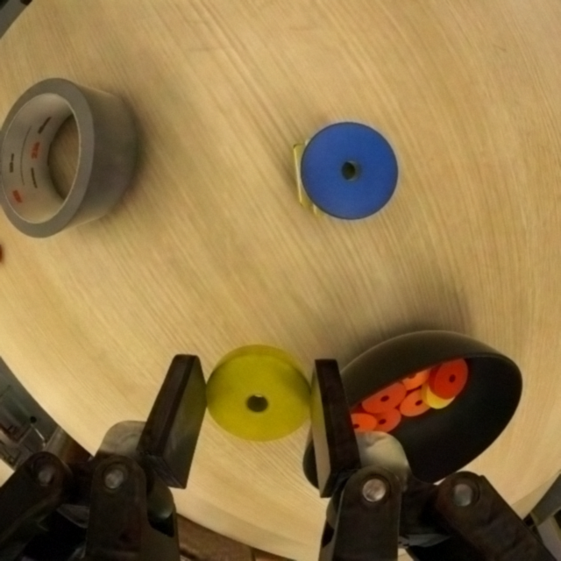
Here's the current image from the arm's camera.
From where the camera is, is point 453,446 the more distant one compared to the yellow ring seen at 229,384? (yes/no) yes
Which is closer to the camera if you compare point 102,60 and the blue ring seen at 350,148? Comparing how far point 102,60 and the blue ring seen at 350,148 are from the camera, the nearer is the blue ring seen at 350,148.
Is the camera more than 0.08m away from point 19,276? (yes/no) yes
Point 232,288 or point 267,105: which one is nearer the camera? In the comparison between point 232,288 and point 267,105, the closer to the camera is point 267,105.
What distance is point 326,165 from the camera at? Point 326,165 appears at a camera distance of 0.092m.
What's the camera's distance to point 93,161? From the lens, point 93,161 is about 0.104m away.
